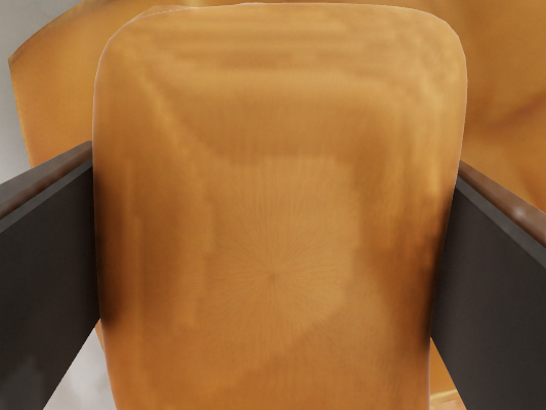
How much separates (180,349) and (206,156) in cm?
3.1

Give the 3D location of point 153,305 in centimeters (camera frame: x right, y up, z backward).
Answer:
(-1.9, -1.6, -7.3)

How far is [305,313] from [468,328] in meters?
0.024

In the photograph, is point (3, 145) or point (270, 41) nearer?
point (270, 41)

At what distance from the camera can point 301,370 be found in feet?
0.246

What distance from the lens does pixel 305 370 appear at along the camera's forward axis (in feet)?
0.246

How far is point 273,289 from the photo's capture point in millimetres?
72

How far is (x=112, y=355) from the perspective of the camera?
0.079 metres

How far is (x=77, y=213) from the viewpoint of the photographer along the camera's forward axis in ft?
0.242

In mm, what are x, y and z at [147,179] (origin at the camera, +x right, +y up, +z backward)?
(-19, 4, -69)

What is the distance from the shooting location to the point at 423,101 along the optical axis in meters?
0.068

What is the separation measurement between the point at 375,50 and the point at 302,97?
0.042ft

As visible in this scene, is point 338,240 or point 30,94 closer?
point 338,240

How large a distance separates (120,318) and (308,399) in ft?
0.109

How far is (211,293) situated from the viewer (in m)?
0.072

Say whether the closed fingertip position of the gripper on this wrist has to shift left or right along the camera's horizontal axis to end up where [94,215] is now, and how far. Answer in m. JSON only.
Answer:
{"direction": "left", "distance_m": 0.030}

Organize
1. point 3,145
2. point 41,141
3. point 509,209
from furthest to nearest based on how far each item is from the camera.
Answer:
1. point 3,145
2. point 41,141
3. point 509,209

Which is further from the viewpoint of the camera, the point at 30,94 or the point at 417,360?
the point at 30,94

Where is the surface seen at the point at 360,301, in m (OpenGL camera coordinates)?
(0.014, -0.015, -0.073)

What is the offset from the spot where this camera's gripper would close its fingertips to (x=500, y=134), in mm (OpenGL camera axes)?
(66, 24, -38)

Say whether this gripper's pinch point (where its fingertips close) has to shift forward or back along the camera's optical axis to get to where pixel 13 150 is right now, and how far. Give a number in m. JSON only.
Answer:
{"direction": "forward", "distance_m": 0.119}

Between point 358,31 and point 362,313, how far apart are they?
1.69 inches

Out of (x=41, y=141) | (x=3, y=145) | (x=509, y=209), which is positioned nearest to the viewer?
(x=509, y=209)

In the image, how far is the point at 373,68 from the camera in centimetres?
6.7

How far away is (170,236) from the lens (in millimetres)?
70

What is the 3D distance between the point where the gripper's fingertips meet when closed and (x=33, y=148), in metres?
0.086
